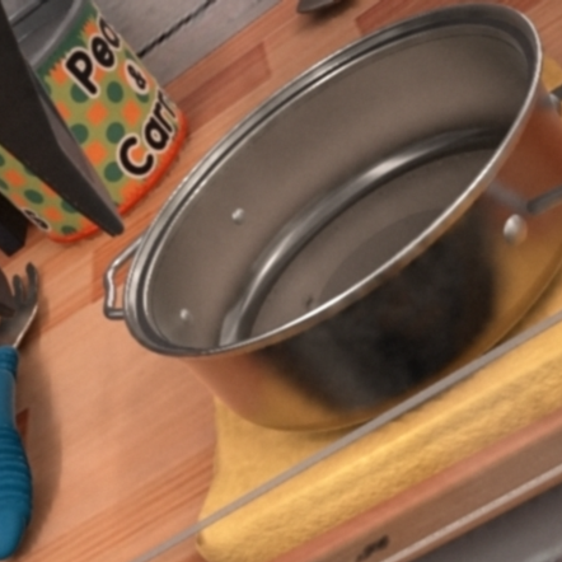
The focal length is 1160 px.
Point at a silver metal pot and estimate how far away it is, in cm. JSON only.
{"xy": [375, 232], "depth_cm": 27.1}
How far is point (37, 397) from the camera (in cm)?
34.6
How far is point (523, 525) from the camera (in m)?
0.259
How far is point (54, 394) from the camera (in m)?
0.340
